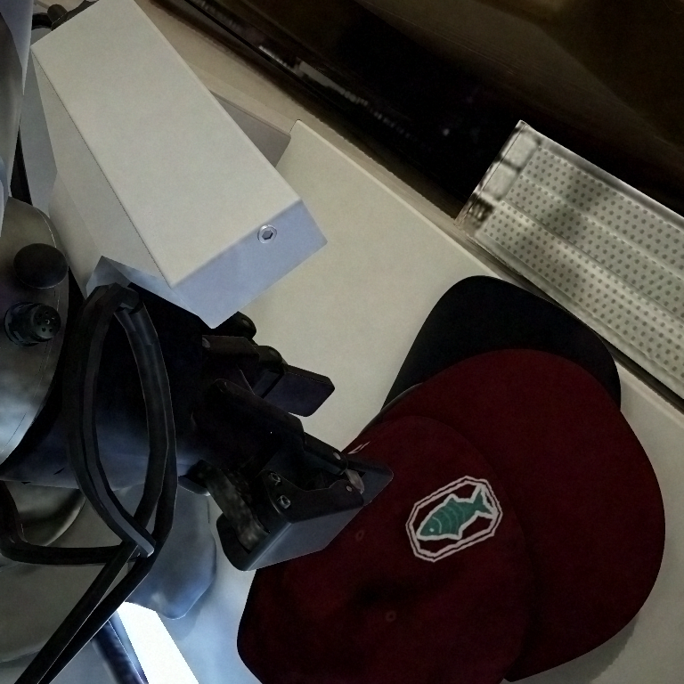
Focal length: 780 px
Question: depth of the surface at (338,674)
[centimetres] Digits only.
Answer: 41.6

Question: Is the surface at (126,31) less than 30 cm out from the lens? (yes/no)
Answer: yes

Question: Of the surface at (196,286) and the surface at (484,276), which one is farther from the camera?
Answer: surface at (484,276)

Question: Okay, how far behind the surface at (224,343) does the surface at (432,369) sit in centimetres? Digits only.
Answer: 20.9

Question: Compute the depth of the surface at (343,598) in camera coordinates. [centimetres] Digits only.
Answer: 43.1

